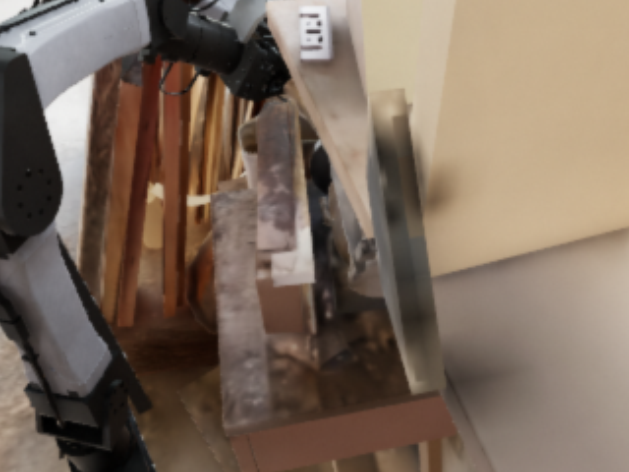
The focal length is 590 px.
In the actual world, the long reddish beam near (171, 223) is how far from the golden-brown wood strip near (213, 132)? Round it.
0.42 metres.
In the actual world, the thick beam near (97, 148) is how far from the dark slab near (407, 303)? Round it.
1.25 metres.
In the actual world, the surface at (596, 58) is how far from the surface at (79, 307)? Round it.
0.47 metres.
